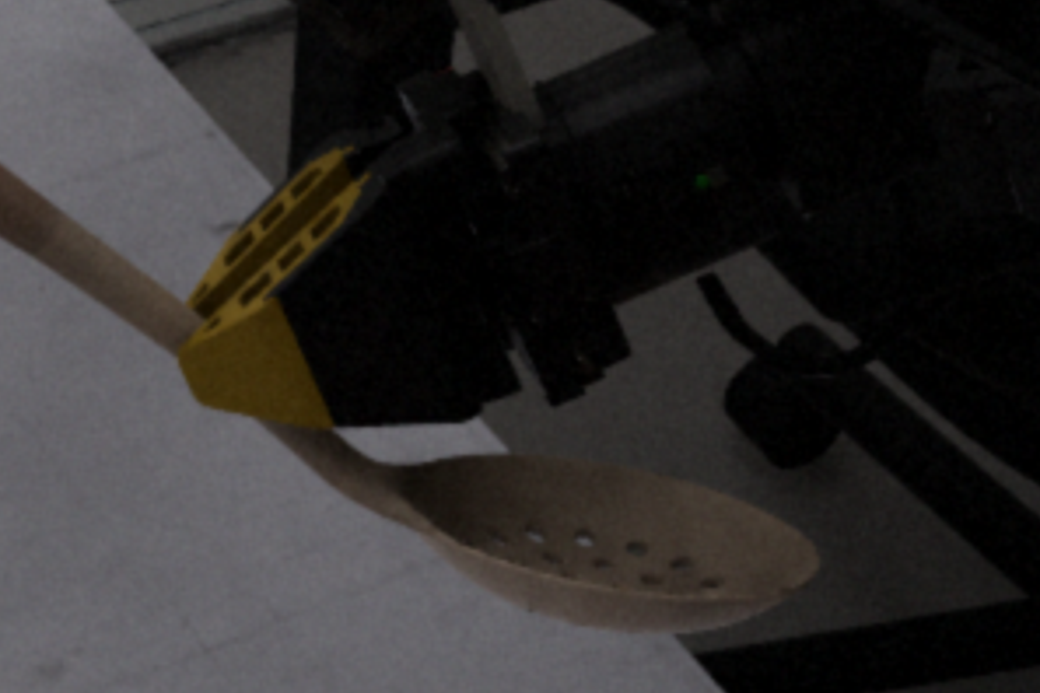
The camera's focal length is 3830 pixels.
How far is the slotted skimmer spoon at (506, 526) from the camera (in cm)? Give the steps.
Real size ≈ 11.5 cm
Endpoints: (343, 494), (804, 586)
Apparent size = sqrt((804 - 343)^2 + (586 - 494)^2) = 470 px
Depth = focal length * real size / apparent size = 3830 * 11.5 / 470 = 93.7 cm
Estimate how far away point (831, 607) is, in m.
2.032
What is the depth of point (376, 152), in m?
0.937
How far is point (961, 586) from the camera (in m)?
2.047
